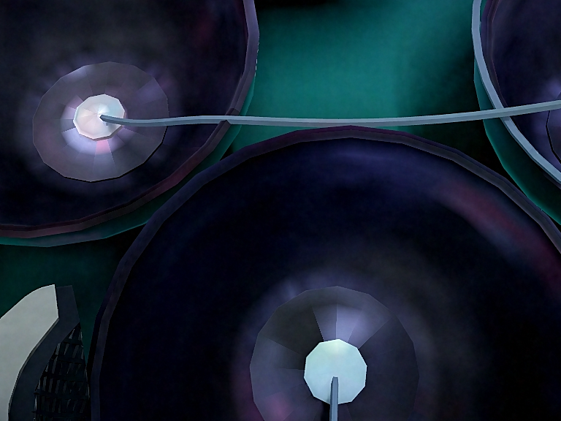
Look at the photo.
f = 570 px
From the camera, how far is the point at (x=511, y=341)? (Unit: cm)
10.1 cm
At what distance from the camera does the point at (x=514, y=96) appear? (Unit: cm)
12.7 cm
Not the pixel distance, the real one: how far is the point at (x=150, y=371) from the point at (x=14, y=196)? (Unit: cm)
5.3 cm
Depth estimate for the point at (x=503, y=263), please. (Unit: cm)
9.9 cm
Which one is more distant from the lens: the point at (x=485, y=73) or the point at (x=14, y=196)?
The point at (x=14, y=196)
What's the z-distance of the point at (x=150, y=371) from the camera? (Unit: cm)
9.5 cm
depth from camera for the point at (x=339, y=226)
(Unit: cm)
10.9 cm
